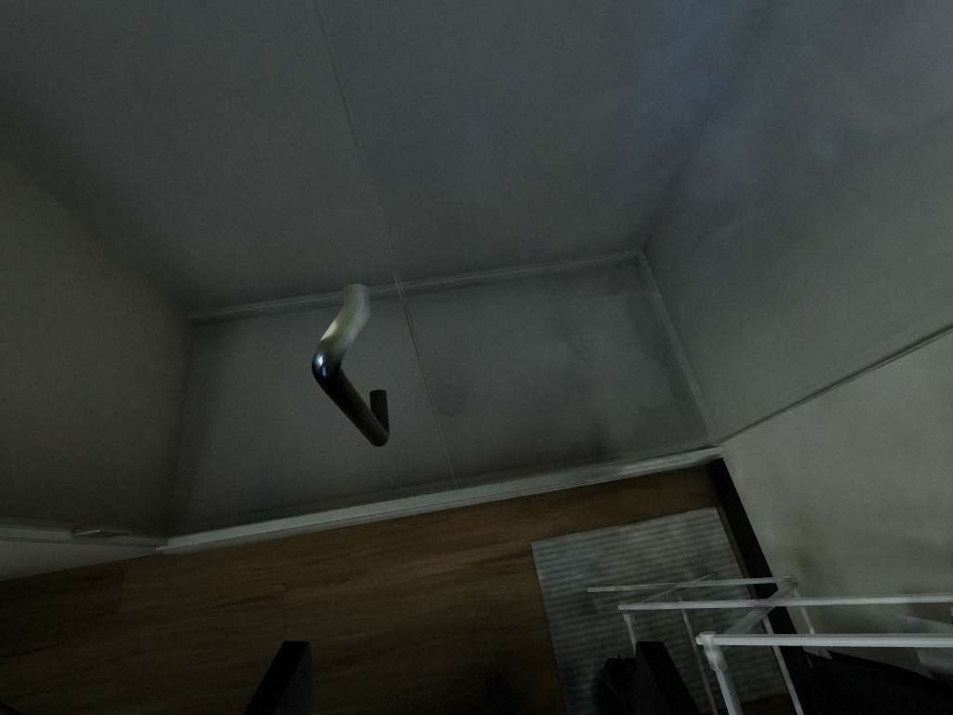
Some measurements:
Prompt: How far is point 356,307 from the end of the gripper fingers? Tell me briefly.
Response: 22.2 cm away.

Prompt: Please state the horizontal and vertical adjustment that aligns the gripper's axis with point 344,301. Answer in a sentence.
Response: You'd move 9.2 cm left and 9.7 cm up.

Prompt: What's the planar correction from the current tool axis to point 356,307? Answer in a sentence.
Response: You'd move 8.2 cm left and 9.3 cm up.

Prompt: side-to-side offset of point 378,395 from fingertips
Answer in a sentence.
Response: I'd say 10.8 cm left.

